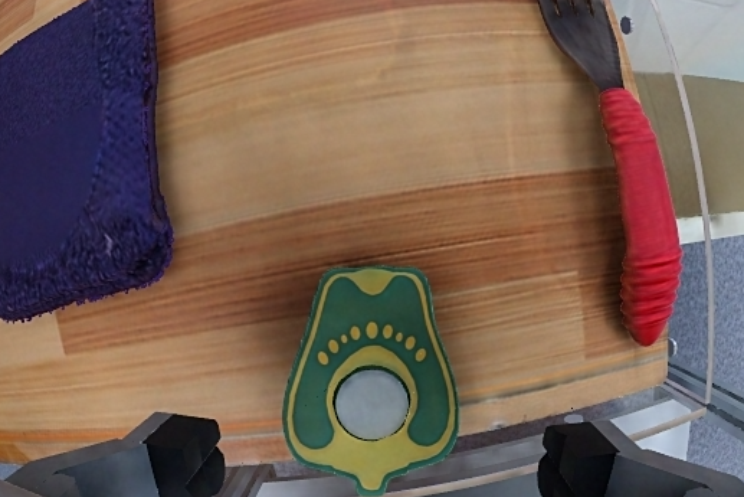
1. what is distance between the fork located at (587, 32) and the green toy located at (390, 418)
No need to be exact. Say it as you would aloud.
thirteen centimetres
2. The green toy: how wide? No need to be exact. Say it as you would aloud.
four centimetres
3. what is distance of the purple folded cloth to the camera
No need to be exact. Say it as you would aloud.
ten centimetres
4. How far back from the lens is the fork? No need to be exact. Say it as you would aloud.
eleven centimetres
